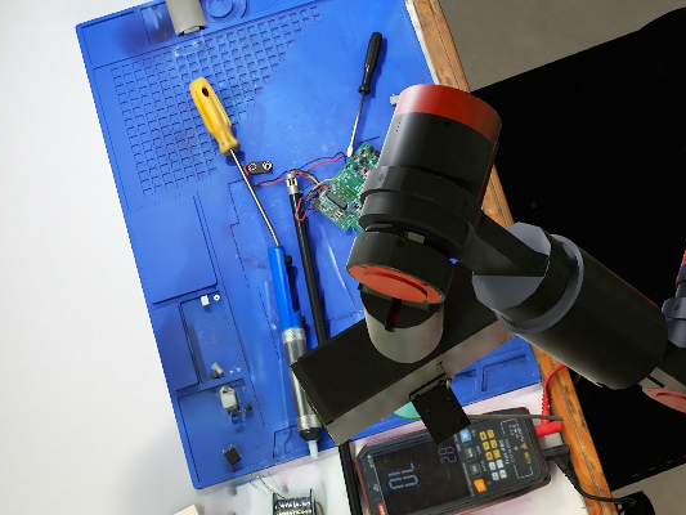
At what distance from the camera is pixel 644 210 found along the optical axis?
1.507 metres

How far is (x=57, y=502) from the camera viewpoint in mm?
934

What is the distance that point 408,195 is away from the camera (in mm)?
543

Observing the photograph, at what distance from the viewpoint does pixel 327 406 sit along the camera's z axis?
2.226 feet

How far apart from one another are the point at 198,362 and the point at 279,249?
116 mm

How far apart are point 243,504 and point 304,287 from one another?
0.607 ft

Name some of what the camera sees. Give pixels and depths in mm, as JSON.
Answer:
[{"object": "black probe plug", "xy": [561, 452], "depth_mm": 902}, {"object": "silver solder wire spool", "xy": [303, 502], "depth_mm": 893}, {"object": "beige-grey cylinder", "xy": [187, 21], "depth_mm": 1046}, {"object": "long black rod", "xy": [321, 327], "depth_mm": 945}, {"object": "yellow screwdriver", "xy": [202, 99], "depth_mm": 1007}]

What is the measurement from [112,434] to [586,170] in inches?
32.27

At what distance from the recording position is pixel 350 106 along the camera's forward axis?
1017mm

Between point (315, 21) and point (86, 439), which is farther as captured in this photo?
point (315, 21)

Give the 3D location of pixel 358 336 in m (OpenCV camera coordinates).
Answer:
(0.009, 0.048, 0.690)

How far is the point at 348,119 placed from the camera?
1.014 metres

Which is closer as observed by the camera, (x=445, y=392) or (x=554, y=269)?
(x=554, y=269)

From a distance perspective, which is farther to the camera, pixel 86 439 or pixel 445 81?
pixel 445 81

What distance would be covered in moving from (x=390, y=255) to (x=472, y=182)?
5.7cm

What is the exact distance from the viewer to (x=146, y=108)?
1034 mm

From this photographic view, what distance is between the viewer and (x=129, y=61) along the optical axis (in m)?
1.048

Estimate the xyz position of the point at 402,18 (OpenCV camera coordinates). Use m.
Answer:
(0.054, -0.216, 1.040)
